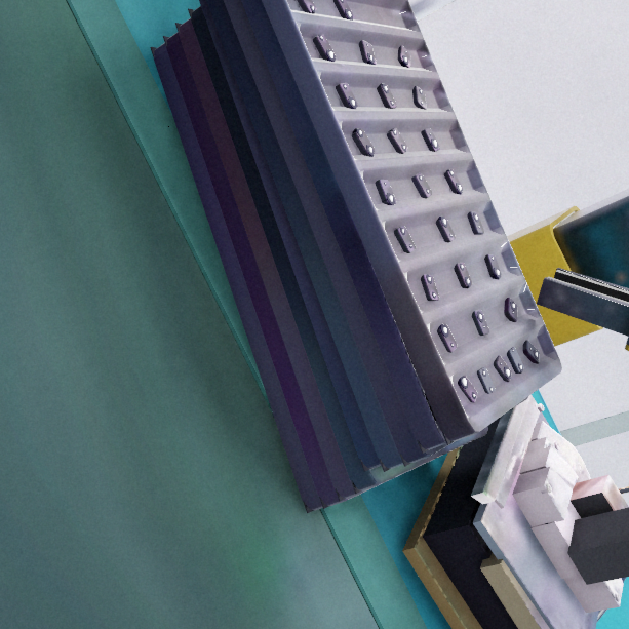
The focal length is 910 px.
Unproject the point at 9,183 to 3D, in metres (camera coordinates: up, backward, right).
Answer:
(0.080, -0.553, -0.186)

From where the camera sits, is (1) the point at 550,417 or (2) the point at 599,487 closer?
(2) the point at 599,487

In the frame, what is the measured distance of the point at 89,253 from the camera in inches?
22.97

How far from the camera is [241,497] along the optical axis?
2.010 feet

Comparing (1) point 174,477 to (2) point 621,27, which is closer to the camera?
(1) point 174,477

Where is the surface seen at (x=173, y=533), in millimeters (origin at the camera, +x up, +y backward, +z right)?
(-133, -558, -85)

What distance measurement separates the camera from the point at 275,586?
0.608m

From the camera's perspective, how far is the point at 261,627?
0.586 m

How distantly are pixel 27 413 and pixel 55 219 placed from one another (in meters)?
0.132

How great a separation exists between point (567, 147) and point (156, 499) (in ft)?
6.472

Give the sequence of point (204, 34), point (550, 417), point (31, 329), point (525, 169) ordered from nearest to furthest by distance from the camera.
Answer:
1. point (31, 329)
2. point (204, 34)
3. point (550, 417)
4. point (525, 169)

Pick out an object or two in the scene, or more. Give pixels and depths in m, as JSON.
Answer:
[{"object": "stacked tray", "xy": [299, 175], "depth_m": 0.605}]

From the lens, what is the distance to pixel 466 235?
0.686 meters

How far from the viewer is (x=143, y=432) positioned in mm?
567

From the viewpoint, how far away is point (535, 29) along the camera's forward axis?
2259 mm

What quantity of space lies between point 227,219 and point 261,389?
0.127m

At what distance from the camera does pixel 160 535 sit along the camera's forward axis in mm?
550

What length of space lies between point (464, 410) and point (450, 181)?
203 mm
